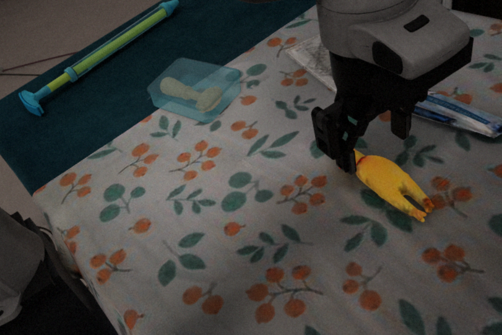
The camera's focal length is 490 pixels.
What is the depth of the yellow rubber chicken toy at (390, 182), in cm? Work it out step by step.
Actual size ≈ 4.0 cm
Endpoints: (379, 196), (401, 169)
Size in pixels = sqrt((401 - 379)^2 + (196 - 169)^2) = 35 px
Depth = focal length * actual size / size in pixels = 490 * 4.0 / 35 = 56.0 cm
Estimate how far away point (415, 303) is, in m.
0.497
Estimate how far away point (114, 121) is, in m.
0.876
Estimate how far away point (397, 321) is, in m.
0.490
